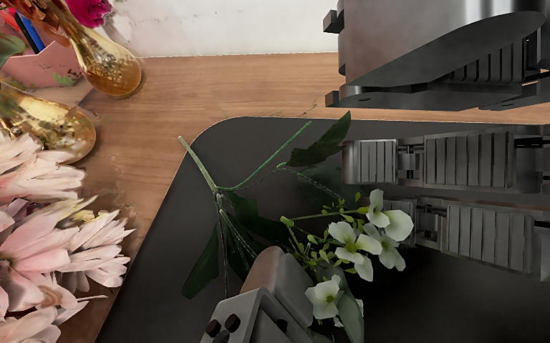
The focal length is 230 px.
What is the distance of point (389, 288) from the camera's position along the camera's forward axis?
149mm

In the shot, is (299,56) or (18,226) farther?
(299,56)

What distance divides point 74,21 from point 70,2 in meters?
0.051

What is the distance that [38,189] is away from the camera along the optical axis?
0.482ft

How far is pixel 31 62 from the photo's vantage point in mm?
333

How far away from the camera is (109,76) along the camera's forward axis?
28.9 centimetres

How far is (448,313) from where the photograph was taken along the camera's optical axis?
137 mm

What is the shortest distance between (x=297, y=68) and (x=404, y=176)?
19.2cm

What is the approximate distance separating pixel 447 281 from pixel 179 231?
0.201m

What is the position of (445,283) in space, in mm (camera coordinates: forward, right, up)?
(145, 110, -72)

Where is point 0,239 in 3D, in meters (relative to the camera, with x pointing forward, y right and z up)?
(0.126, -0.153, -0.038)

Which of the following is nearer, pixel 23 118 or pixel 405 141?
pixel 405 141

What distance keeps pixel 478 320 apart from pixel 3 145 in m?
0.313

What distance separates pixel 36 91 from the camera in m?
0.378

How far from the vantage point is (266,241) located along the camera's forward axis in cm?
17.8

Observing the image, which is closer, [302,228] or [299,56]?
[302,228]

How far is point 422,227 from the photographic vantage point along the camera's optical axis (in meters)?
0.113
